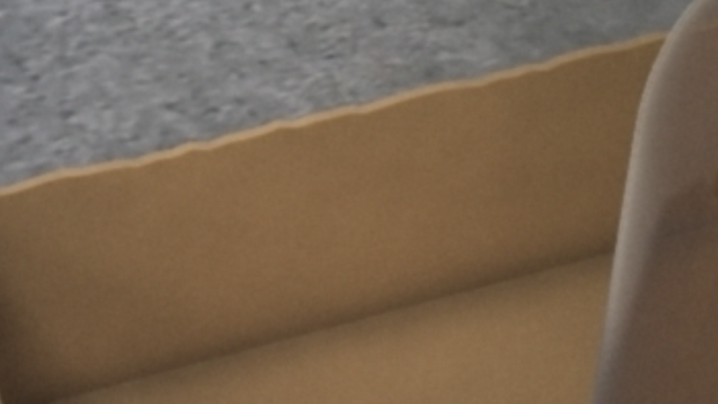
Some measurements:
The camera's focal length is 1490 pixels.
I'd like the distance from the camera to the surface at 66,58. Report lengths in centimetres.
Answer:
29.4
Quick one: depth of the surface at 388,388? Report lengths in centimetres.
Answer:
22.7
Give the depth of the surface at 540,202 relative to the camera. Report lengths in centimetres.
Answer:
23.4
